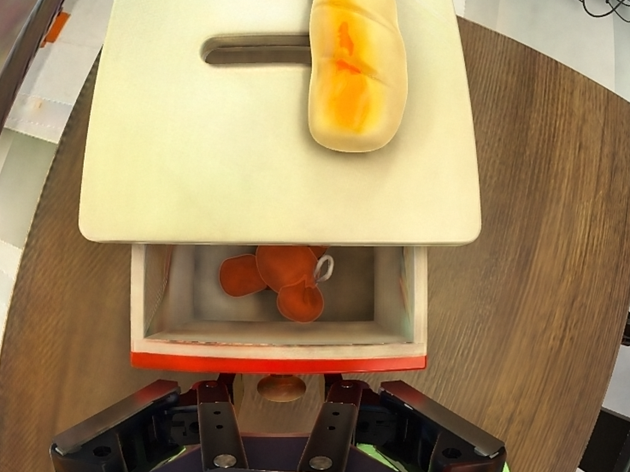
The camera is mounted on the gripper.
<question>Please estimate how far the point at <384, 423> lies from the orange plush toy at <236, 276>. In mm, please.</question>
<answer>Around 109 mm.</answer>
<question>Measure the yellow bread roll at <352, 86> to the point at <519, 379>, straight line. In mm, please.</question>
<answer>Around 232 mm.</answer>
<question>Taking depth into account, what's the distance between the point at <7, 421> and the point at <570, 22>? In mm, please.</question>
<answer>Around 1627 mm.</answer>
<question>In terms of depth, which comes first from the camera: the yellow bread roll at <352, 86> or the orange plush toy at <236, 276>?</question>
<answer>The yellow bread roll.</answer>
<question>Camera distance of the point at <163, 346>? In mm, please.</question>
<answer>Around 144 mm.</answer>
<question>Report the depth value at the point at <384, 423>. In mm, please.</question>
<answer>Around 143 mm.</answer>
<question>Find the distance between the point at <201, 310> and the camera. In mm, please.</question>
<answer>Around 226 mm.</answer>
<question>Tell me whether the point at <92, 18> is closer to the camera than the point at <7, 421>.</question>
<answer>No.</answer>
